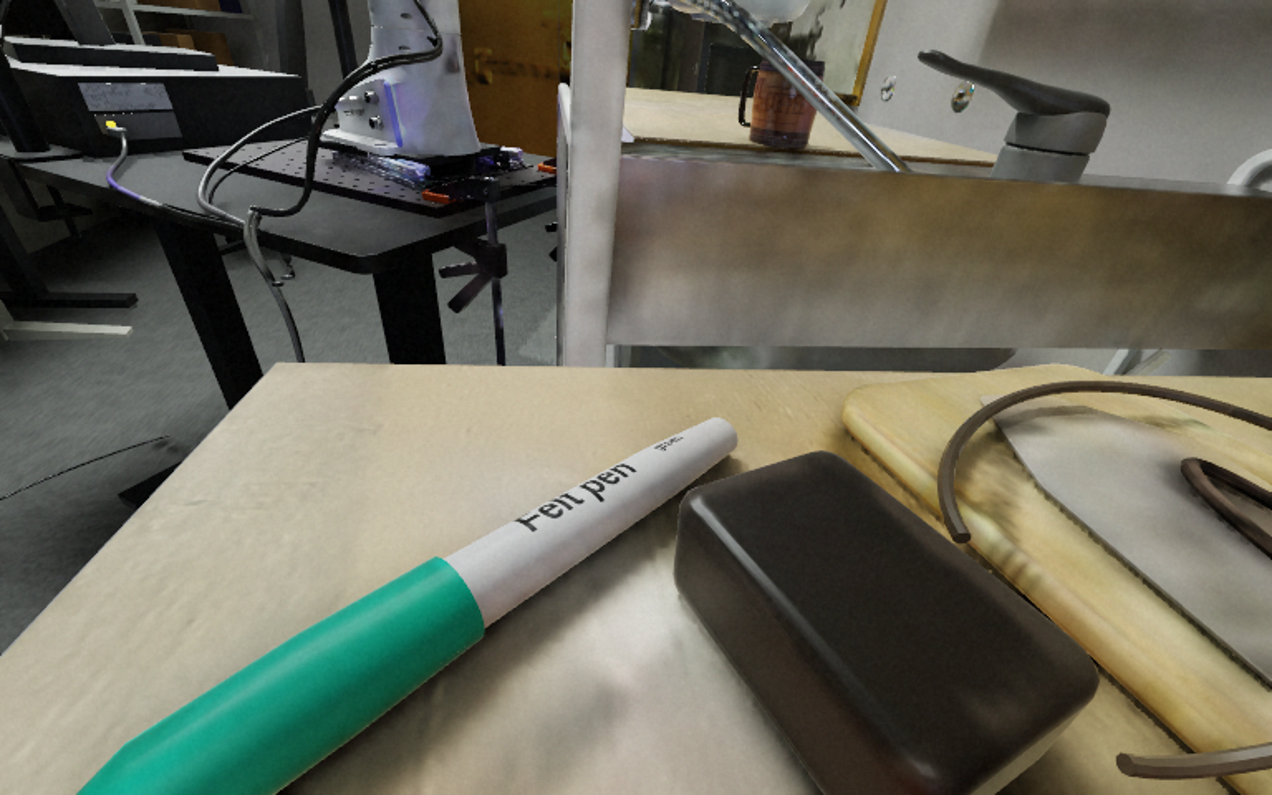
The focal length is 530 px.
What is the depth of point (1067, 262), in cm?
28.5
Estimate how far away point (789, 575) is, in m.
0.087
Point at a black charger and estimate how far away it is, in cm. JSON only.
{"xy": [979, 684], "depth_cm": 7.4}
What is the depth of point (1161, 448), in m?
0.154
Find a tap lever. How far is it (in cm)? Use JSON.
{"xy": [1035, 95], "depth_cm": 27.5}
